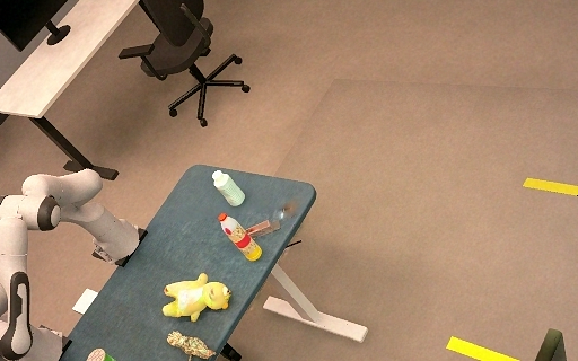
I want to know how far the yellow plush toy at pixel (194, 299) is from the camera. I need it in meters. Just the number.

2.3

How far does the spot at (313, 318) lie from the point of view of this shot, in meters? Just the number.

3.1

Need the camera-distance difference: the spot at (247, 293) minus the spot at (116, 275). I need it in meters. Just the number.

-0.4

